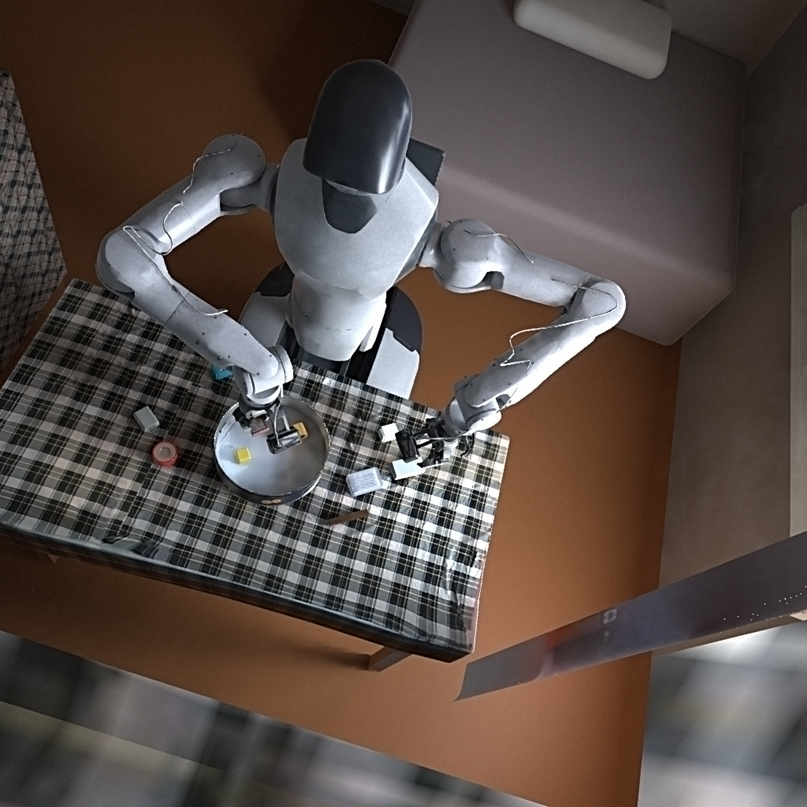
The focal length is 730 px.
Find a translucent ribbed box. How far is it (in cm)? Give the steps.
Location: (356, 486)
Edge pixels: (348, 486), (380, 476)
Apparent size = √((380 - 348)² + (486 - 476)²) = 34 px
True size ≈ 8.2 cm
Depth = focal length × true size / apparent size = 730 × 8.2 / 34 = 176.1 cm
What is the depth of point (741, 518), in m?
2.309
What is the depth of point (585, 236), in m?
2.726
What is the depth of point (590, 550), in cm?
265.7
